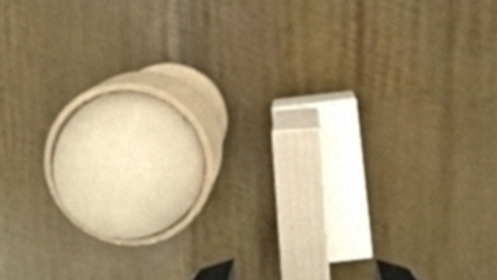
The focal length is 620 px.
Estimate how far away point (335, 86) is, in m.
0.234
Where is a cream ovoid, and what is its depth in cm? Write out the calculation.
Position in the image: (123, 152)
Endpoints: (75, 113), (180, 217)
Size in the image = sqrt((180 - 75)^2 + (217 - 113)^2) = 148 px
True size: about 4.0 cm
Depth = focal length * true size / size in the image = 620 * 4.0 / 148 = 16.8 cm
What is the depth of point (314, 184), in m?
0.193
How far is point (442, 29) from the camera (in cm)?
23.1
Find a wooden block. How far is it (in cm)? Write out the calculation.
Position in the image: (291, 146)
Endpoints: (278, 211), (324, 208)
Size in the image = sqrt((324 - 278)^2 + (211 - 208)^2) = 46 px
True size: about 1.5 cm
Depth = focal length * true size / size in the image = 620 * 1.5 / 46 = 20.2 cm
